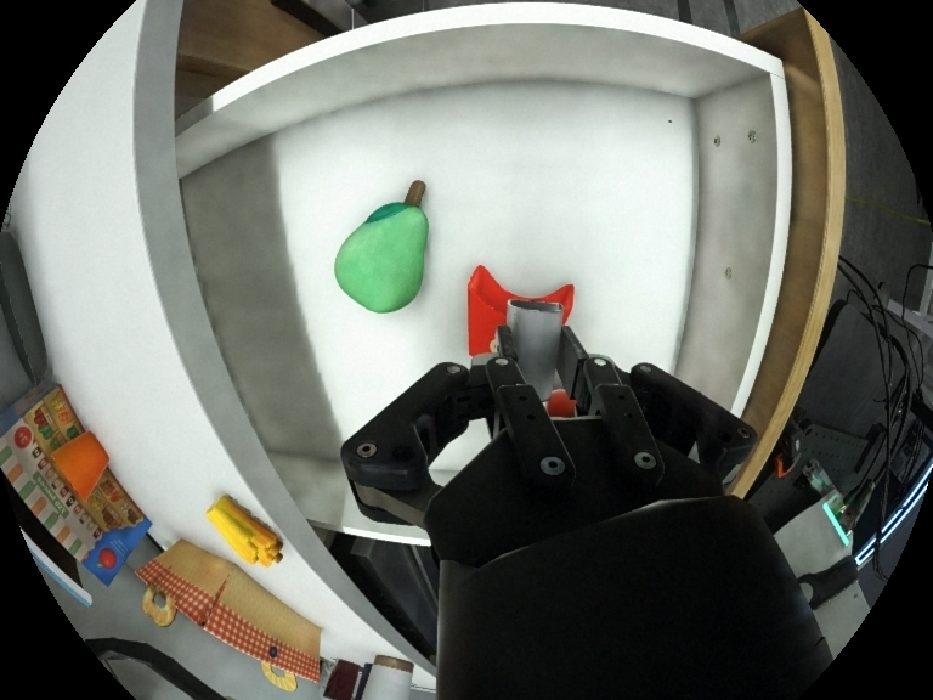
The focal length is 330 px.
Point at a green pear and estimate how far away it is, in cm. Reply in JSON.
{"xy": [375, 259], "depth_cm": 19.9}
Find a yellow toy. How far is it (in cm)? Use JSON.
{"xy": [256, 541], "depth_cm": 17.0}
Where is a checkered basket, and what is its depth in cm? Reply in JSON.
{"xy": [190, 574], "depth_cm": 23.7}
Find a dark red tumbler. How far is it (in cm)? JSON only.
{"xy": [344, 669], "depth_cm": 59.3}
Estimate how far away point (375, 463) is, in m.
0.078
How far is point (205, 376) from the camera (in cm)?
14.1
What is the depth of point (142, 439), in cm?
17.7
